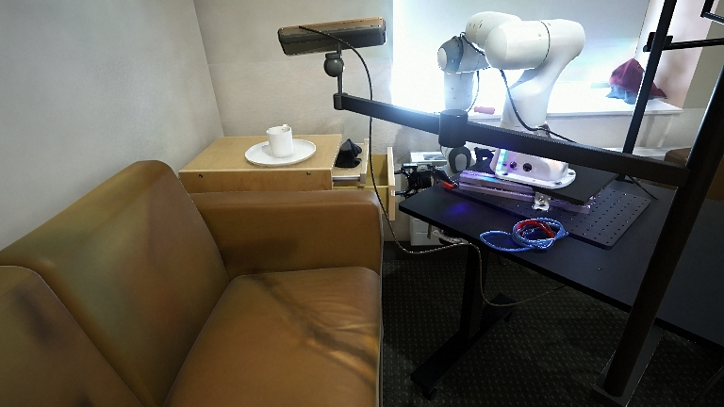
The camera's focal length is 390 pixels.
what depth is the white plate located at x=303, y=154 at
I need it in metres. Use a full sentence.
The camera depth at the white plate located at x=303, y=154 is 1.49m.

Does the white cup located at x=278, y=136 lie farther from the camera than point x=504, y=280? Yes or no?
no

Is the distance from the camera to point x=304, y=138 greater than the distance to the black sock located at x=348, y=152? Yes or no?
yes

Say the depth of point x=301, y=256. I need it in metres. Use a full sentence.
The depth of point x=301, y=256 is 1.29m.

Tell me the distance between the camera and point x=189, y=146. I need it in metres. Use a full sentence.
Point x=189, y=146 appears at a camera distance of 1.52m.

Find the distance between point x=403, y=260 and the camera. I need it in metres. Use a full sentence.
The camera is separated from point x=403, y=260 by 2.12m.

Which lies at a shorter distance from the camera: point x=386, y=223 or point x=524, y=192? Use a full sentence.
Looking at point x=386, y=223 and point x=524, y=192, what sits nearer the lens is point x=524, y=192.

